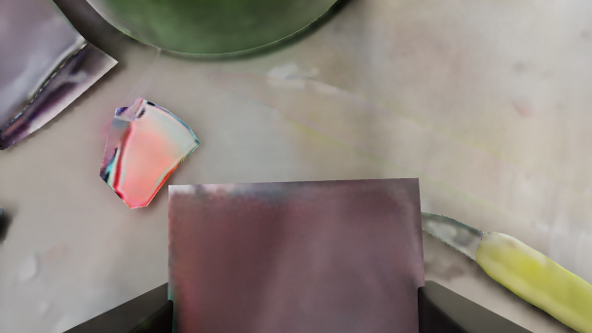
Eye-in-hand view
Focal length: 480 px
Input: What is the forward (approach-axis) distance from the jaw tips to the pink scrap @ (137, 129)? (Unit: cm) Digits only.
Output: 6.7
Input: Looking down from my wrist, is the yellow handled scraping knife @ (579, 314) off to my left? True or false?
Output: false
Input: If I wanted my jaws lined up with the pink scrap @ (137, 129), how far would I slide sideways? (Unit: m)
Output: left by 0.053
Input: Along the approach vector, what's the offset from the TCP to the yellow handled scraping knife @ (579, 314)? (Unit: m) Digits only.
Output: 0.037
